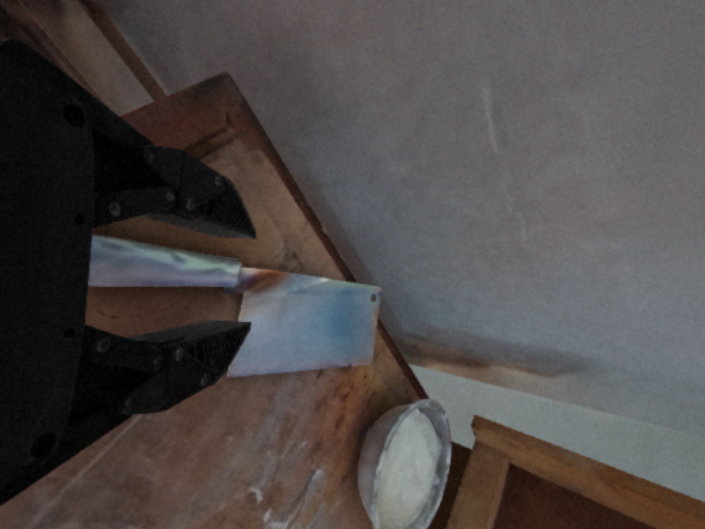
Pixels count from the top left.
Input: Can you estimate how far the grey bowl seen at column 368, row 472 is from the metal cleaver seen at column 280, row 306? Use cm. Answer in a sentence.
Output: I get 19.0 cm.
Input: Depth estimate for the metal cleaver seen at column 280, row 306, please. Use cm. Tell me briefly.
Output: Estimated at 27.1 cm.
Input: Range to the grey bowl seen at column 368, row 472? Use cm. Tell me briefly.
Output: 30.5 cm.
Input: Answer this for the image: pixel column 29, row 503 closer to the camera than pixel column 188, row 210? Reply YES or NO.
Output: NO
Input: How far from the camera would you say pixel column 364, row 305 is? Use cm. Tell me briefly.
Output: 35.1 cm.
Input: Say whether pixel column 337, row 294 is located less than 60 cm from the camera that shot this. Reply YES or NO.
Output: YES
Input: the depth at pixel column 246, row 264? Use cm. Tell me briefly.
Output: Somewhere near 25.6 cm.
